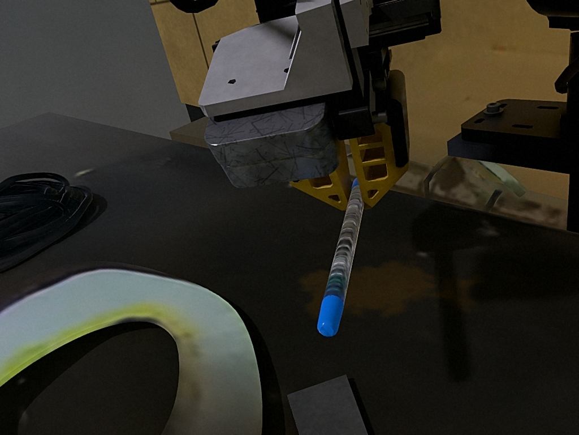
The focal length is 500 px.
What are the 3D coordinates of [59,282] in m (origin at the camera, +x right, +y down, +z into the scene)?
(-0.165, 0.046, 0.359)

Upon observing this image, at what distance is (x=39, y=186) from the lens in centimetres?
49.9

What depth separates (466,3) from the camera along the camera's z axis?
72.7 cm

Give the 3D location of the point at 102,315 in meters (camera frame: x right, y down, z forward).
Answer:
(-0.111, 0.058, 0.296)

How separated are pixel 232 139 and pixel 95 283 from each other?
220 mm

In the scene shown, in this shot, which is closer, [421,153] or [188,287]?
[188,287]

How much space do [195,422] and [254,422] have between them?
25mm

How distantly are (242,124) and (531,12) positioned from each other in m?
0.65

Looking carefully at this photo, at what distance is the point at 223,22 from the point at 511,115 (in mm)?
933

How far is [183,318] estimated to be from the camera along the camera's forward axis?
10.74 inches

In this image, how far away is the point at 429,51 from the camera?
80.8cm

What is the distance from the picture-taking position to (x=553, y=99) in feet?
2.29

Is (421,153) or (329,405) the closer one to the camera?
(329,405)

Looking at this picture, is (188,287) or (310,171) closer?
(310,171)

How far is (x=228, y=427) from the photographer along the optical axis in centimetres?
19.5

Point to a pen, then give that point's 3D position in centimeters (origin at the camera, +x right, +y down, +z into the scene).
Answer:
[332, 295], at (1.6, 2.9, 18.5)

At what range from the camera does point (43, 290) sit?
35.2 centimetres

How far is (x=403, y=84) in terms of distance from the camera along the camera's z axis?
0.811 feet
